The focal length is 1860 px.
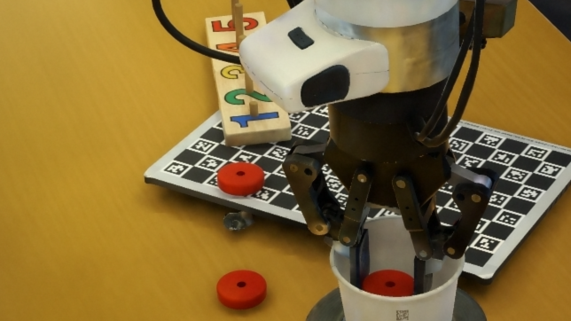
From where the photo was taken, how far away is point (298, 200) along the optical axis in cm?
120.9

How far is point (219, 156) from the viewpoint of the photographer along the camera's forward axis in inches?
58.59

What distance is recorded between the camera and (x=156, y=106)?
1.586 meters

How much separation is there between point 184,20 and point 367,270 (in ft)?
1.699

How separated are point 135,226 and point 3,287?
0.385 feet

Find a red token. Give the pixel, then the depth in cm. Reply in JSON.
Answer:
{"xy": [248, 290], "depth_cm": 136.0}

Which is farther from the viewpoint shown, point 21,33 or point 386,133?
point 21,33

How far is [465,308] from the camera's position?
127.6 centimetres

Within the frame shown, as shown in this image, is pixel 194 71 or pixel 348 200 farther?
pixel 194 71

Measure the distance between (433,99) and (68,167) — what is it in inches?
18.87

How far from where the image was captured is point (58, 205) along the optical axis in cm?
147.6

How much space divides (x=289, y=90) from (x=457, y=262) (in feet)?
0.726

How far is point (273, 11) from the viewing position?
1.707 m

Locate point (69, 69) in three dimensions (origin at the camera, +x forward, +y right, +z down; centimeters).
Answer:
(164.2, -19.1, -8.0)

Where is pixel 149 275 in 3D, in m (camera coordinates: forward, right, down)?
(1.397, -0.102, 0.086)

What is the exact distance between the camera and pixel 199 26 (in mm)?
1692

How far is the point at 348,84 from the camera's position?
1.089m

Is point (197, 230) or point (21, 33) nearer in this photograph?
point (197, 230)
